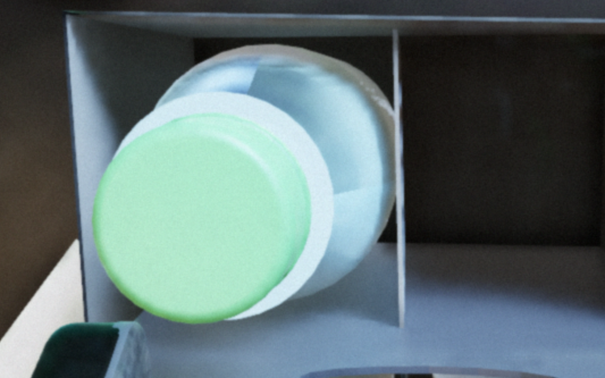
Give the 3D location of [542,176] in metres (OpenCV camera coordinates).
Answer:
(0.064, -0.003, 0.291)

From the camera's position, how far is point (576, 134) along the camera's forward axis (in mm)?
289

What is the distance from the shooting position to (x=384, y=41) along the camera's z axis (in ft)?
0.956

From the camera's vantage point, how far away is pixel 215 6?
0.973 ft

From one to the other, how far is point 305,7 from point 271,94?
0.395 feet

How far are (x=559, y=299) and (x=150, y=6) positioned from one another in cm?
14.0

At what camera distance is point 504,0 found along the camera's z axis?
0.289 m

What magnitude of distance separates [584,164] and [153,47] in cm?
11.8

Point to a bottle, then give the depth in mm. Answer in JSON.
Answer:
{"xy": [236, 133], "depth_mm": 135}

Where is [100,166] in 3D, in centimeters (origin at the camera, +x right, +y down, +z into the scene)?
(-3.6, -0.4, 20.4)

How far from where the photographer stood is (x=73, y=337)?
0.085 meters

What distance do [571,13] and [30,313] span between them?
0.544ft

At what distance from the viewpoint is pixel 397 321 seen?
7.82 inches

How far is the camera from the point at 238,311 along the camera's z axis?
137 millimetres

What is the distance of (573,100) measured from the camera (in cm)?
28.8
